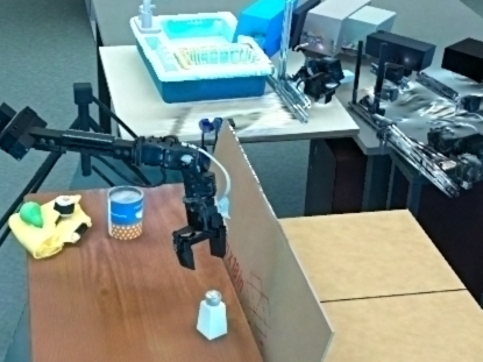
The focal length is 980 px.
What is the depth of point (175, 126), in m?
2.173
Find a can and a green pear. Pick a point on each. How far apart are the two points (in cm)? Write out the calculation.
Can: at (120, 218), depth: about 177.6 cm
Green pear: at (29, 215), depth: about 178.7 cm
Difference in the image plane: about 16.6 cm
Depth difference = 178.7 - 177.6 = 1.1 cm
Distance = sqrt(difference in the image plane^2 + depth difference^2) = sqrt(16.6^2 + 1.1^2) = 16.6 cm
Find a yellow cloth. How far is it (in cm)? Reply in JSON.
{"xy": [41, 240], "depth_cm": 174.1}
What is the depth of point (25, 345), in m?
2.195
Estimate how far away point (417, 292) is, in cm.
166.5
